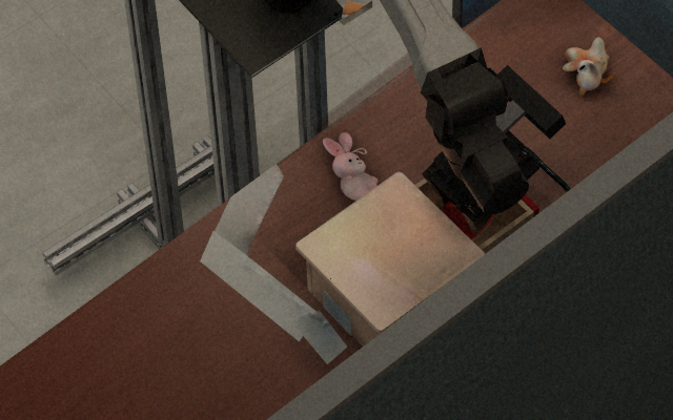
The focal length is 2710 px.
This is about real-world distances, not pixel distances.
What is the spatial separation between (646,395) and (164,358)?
635 mm

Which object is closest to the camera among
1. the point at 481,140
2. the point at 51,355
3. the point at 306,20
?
the point at 481,140

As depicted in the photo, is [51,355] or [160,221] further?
[160,221]

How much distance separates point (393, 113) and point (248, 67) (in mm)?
184

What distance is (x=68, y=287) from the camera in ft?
13.162

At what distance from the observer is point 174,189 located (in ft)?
12.756

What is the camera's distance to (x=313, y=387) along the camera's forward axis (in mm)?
2714

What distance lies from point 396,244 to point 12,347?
3.547ft

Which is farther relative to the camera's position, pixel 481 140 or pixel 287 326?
pixel 287 326

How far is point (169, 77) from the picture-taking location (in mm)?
4218

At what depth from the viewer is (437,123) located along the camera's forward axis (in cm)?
288.5

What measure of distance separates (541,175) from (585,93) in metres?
0.132

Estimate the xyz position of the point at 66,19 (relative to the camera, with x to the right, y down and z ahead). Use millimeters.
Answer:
(-426, -301, 4283)

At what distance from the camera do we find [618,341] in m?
3.145

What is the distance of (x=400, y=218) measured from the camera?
305.4 cm

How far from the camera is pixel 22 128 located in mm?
4170

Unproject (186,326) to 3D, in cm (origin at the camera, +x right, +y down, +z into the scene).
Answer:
(-17.2, 13.3, 310.5)
